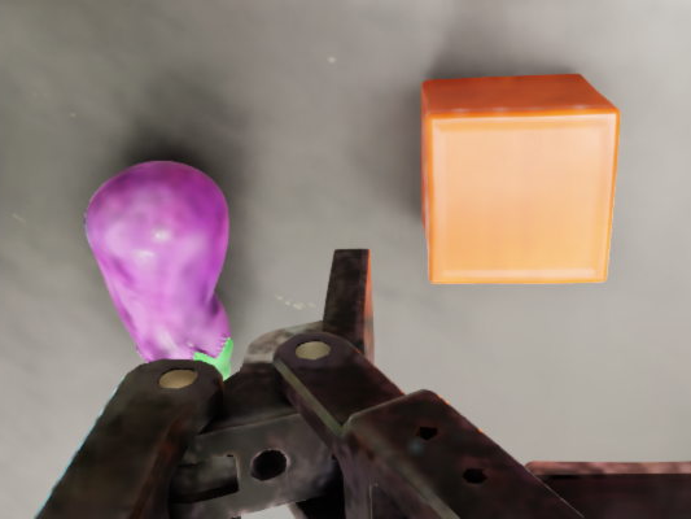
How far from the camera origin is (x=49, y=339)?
29.1cm

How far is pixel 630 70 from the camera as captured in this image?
0.245 m

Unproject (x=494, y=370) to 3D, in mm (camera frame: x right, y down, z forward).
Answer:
(51, 38, 287)

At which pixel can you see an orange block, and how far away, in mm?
(494, 153), 211 mm

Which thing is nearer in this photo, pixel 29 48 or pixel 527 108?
pixel 527 108

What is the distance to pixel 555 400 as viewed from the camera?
291mm

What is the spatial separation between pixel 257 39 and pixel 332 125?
0.109ft

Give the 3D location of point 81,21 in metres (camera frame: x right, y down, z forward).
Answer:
(-0.077, -0.069, 0.247)

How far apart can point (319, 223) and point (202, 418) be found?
0.528ft

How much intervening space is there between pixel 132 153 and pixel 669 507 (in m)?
0.208

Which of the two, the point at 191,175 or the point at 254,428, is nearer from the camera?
the point at 254,428

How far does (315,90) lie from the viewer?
252mm

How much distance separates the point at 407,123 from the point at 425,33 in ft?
0.089

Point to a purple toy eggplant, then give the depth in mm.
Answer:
[171, 287], 242 mm

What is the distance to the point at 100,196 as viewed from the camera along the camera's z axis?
0.239 m

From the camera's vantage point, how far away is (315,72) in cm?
25.0

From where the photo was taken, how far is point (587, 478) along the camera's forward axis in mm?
97

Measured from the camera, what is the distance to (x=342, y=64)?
0.815 ft

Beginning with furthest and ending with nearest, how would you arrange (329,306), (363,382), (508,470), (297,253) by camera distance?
(297,253) > (329,306) > (363,382) > (508,470)
